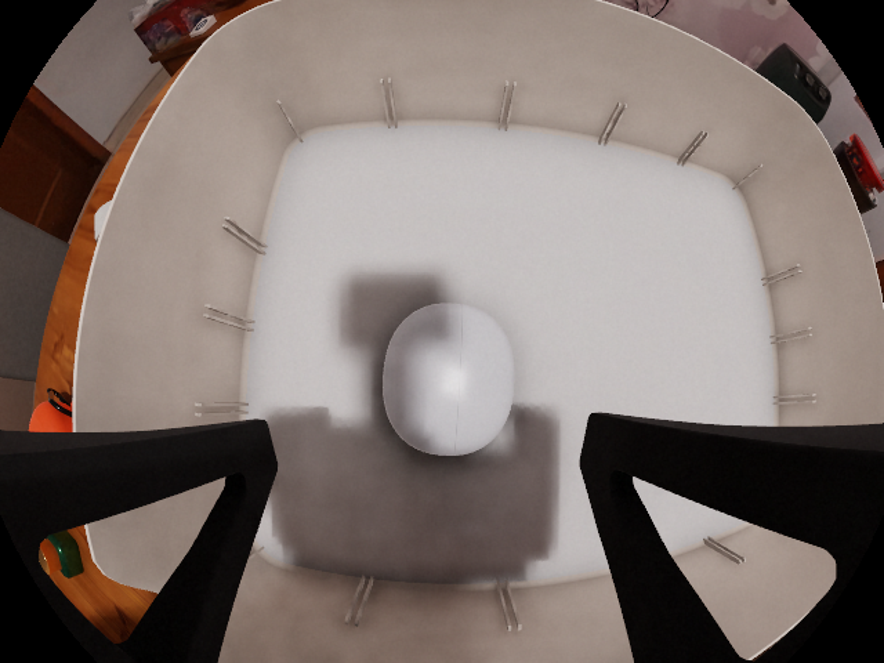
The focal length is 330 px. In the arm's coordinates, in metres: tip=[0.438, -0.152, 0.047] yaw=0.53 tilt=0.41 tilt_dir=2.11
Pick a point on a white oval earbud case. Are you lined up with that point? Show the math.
White oval earbud case: at (433, 358)
Going straight down, the gripper lands at: (429, 429)
Offset right in the picture ≈ 0.002 m
Offset up in the picture ≈ 0.025 m
Picture right, in the arm's axes = (cos(yaw), sin(yaw)) = (cos(0.53), sin(0.53)) = (0.863, 0.506)
Picture up, in the arm's axes = (-sin(yaw), cos(yaw)) = (-0.506, 0.863)
Move = offset right · picture right + offset up · picture up = 0.002 · (0.863, 0.506) + 0.025 · (-0.506, 0.863) = (-0.011, 0.023) m
Goal = tip + move = (0.438, -0.152) + (-0.011, 0.023) = (0.427, -0.129) m
Distance to move = √((-0.011)² + 0.023²) = 0.025 m
Lined up (within 0.02 m)? 0.025 ≥ 0.02, so no
